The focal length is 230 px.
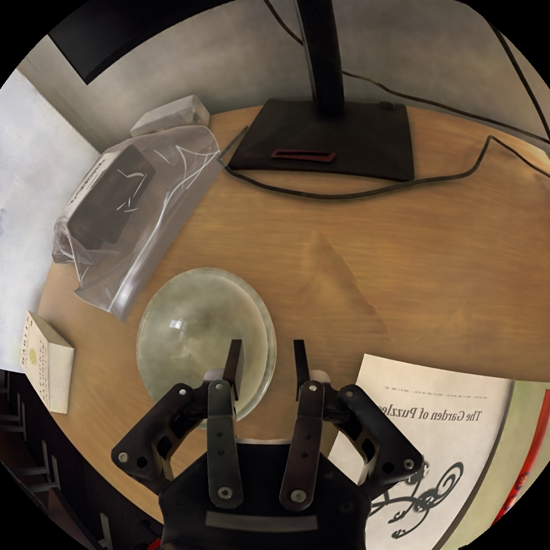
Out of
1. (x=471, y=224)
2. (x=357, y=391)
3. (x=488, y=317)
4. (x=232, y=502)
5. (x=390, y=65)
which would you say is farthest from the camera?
(x=390, y=65)

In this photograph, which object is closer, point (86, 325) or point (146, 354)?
point (146, 354)

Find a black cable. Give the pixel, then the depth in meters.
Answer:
(229, 171), 0.290 meters

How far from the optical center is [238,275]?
0.245 metres

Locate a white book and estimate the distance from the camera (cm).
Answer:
(44,365), 22.5 cm

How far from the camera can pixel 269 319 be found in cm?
15.6

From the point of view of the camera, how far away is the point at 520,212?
0.577 feet

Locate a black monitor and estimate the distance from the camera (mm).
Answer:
(372, 148), 248 mm

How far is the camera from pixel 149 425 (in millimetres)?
78

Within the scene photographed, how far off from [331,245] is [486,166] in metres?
0.294

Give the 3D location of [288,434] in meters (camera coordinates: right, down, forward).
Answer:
(0.012, 0.147, 0.176)

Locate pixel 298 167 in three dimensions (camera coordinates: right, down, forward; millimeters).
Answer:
(31, -138, 271)

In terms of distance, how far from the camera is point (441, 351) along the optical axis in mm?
166

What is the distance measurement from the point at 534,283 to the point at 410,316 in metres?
0.193

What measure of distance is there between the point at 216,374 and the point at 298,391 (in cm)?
4.8

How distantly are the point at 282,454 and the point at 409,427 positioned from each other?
118mm

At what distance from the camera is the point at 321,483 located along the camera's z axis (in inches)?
2.37

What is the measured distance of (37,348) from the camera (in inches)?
9.56

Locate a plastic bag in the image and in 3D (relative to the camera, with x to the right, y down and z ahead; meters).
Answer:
(128,230), at (-0.186, -0.056, 0.246)

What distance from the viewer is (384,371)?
0.470 feet
